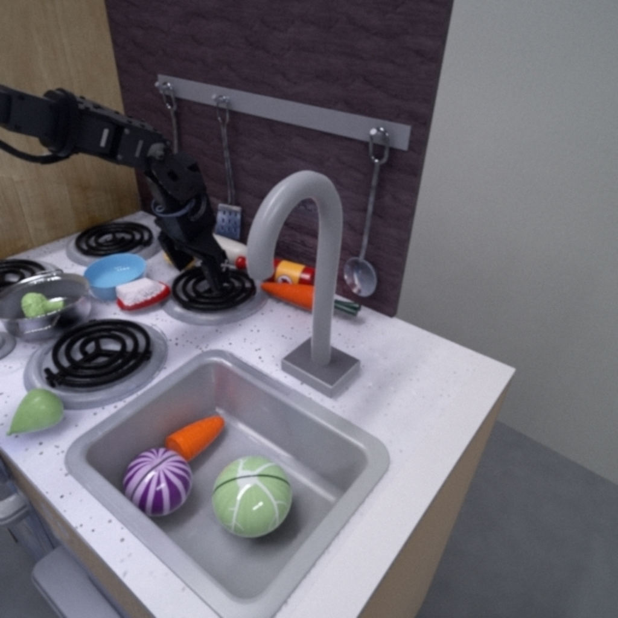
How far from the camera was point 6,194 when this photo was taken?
60.8 centimetres

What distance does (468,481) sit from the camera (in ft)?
1.887

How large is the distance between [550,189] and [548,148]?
72mm

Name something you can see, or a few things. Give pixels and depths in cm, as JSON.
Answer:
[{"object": "green pear-shaped toy", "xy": [47, 409], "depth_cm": 38.8}, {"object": "silver hanging utensil", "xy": [354, 276], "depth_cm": 55.7}, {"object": "orange carrot", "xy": [280, 289], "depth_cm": 56.5}]

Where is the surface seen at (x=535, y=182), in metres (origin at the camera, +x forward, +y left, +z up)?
(0.865, -0.421, 0.235)

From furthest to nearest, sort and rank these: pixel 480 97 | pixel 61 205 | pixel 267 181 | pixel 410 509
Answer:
1. pixel 480 97
2. pixel 61 205
3. pixel 267 181
4. pixel 410 509

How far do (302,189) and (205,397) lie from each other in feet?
0.890

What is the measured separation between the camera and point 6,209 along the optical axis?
61.6 cm

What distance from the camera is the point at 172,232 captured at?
0.502m

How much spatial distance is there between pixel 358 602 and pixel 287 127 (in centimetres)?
45.9

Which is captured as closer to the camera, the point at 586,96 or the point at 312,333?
the point at 312,333

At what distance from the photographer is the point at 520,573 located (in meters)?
0.850

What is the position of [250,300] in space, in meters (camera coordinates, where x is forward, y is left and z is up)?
(0.576, 0.072, 0.011)

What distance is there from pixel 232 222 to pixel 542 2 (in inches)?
24.23

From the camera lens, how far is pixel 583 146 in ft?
2.595

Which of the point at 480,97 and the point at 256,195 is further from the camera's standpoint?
the point at 480,97

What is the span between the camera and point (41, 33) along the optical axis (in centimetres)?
57.1

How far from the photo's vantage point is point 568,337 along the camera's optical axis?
94.6 centimetres
